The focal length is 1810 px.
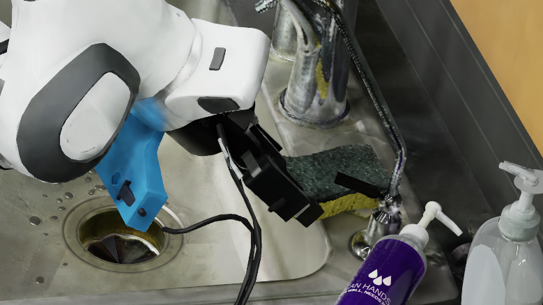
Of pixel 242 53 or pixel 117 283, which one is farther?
pixel 117 283

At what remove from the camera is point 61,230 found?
171.7 cm

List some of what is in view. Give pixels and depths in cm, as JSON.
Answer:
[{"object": "small water tap spout", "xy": [263, 5], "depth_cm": 144.3}, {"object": "purple bottle", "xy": [390, 284], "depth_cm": 143.6}]

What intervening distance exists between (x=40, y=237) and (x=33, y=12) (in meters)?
0.43

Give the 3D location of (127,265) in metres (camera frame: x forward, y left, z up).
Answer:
(1.693, 0.135, -0.106)

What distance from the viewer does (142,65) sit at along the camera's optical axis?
1.37m

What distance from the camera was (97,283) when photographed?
166.3 centimetres

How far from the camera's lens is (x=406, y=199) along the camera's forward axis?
1.60 m

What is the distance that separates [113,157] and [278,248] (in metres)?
0.29

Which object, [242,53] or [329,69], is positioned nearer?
[242,53]

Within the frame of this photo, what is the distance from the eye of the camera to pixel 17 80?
1.32m

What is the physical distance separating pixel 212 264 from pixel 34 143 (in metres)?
0.42

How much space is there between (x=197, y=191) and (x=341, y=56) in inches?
9.38

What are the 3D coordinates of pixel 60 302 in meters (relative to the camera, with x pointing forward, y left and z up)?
(1.437, 0.167, -0.119)

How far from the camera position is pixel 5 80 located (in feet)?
4.36

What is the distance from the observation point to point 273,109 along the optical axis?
168.7 cm

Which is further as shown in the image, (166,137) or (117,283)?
(166,137)

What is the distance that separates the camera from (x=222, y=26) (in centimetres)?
140.9
